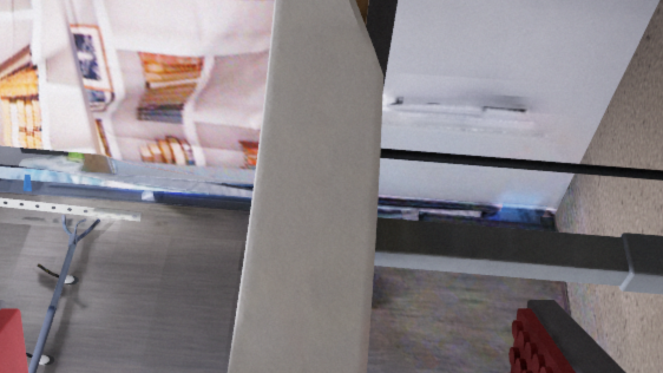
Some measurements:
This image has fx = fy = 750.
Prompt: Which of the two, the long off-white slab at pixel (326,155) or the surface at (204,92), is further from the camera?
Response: the surface at (204,92)

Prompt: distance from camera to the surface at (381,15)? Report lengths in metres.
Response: 0.814 metres

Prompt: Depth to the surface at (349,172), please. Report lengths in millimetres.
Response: 126 millimetres

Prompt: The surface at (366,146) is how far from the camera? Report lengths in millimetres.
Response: 129 millimetres

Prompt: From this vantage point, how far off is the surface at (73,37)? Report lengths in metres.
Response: 1.275 metres

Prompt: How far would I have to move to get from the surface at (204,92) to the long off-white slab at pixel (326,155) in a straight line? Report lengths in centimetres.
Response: 125.5 centimetres

